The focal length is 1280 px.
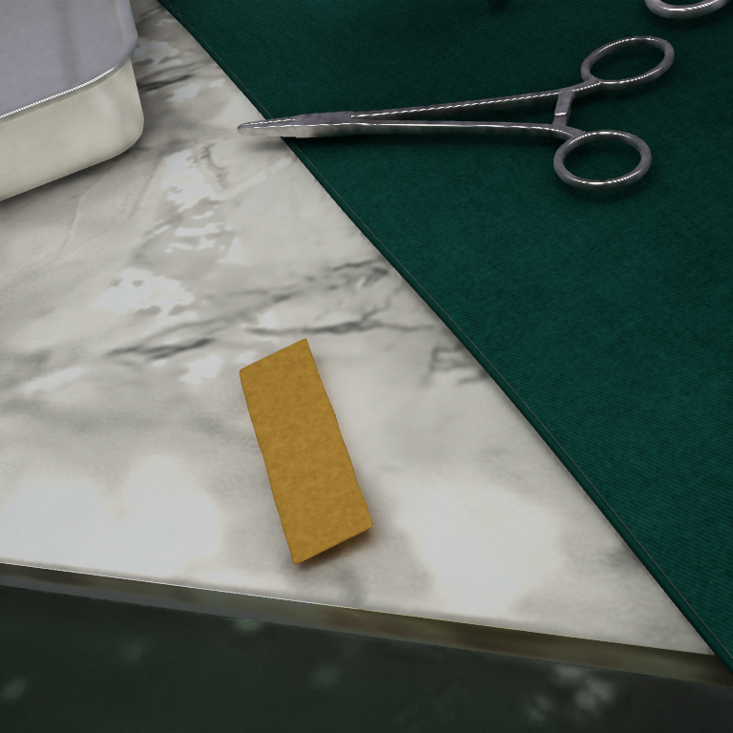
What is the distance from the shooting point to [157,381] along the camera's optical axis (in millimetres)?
328

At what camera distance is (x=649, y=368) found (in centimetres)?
28.2

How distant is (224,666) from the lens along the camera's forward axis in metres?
0.260

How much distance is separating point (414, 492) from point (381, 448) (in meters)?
0.016

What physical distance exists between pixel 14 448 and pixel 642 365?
0.157m

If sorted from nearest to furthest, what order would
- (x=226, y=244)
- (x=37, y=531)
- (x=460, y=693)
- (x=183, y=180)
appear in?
(x=460, y=693)
(x=37, y=531)
(x=226, y=244)
(x=183, y=180)

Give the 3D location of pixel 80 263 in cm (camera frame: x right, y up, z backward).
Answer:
(-8.3, 3.0, -37.4)

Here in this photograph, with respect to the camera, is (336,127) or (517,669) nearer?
(517,669)

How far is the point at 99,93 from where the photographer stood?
1.276ft

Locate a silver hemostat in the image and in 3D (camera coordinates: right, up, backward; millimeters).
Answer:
(357, 122), at (-3, 71, -371)

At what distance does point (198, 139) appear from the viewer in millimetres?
405

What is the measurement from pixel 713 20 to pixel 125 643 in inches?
9.48

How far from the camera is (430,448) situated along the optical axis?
286 mm

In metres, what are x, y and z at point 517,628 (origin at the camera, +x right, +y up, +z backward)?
(0.029, -0.050, -0.247)

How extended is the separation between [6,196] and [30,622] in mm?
171

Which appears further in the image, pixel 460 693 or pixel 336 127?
pixel 336 127

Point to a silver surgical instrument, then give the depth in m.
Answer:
(701, 9), 0.366 m

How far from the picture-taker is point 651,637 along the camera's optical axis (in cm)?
23.8

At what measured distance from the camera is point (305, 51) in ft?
1.386
